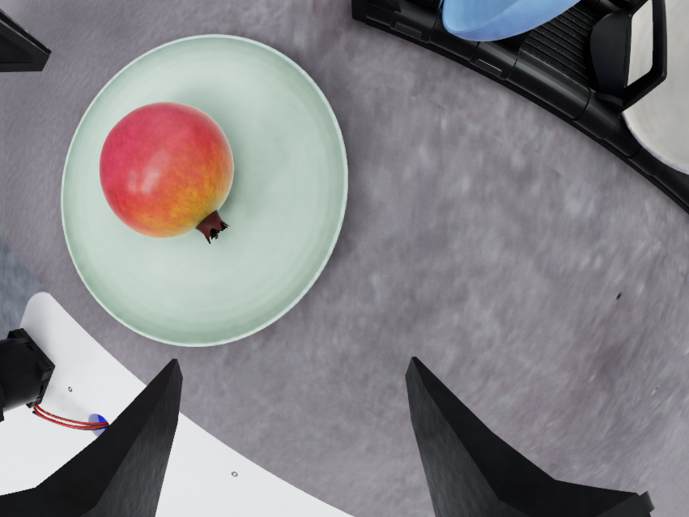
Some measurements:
Who's closer to the camera, the red pomegranate seen at (159, 164) or the point at (206, 308)?
The red pomegranate seen at (159, 164) is closer.
Tell me if the point at (414, 0) is farther away than the point at (130, 354). True or false?
false
Can you tell how far the point at (601, 134) is from the camera?
0.205 m or so.
Determine whether the point at (157, 491) or the point at (180, 455) is closer to the camera.
The point at (157, 491) is in front.
So how far away from us is the point at (231, 52) in this picture?
Somewhere near 0.209 m.
Straight-line distance, the red pomegranate seen at (159, 164) to the point at (231, 52)?
Somewhere around 0.110 m.
Estimate how far the point at (206, 308) lies from the point at (601, 134) in the physical scene.
Somewhere around 0.291 m.
Please compute the straight-line distance between the point at (130, 354) and the point at (414, 0).
Just about 0.316 m.
